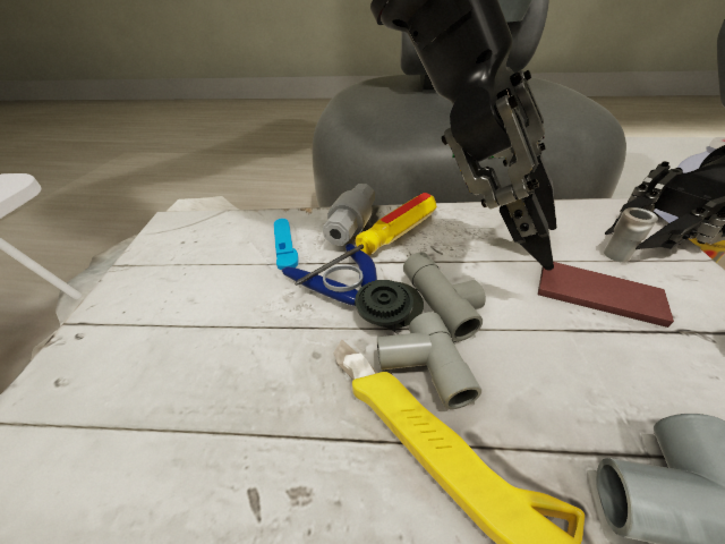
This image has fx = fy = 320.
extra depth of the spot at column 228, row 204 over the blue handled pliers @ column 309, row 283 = 537 mm
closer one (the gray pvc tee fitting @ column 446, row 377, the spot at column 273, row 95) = the gray pvc tee fitting @ column 446, row 377
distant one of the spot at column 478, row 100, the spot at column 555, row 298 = the spot at column 555, row 298
